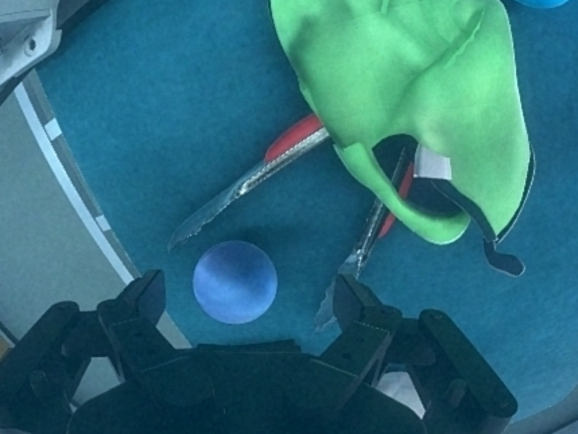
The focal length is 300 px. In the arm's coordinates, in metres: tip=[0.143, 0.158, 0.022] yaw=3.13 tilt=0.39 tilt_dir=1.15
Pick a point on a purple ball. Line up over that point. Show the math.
Purple ball: pixel (239, 283)
Where the gripper would land: (268, 209)
Error right in the picture ≈ -0.012 m
Error up in the picture ≈ -0.025 m
Picture right, in the arm's axes = (cos(yaw), sin(yaw)) = (cos(3.13), sin(3.13)) = (-1.000, 0.012)
Picture up, in the arm's axes = (-sin(yaw), cos(yaw)) = (-0.012, -1.000)
Move = error right × picture right + error up × picture up = -0.012 × (-1.000, 0.012) + (-0.025) × (-0.012, -1.000) = (0.012, 0.025) m
Goal = tip + move = (0.143, 0.158) + (0.012, 0.025) = (0.155, 0.183) m
Length of the move = √(0.012² + 0.025²) = 0.028 m
Already lined up (within 0.02 m)? 0.028 ≥ 0.02, so no
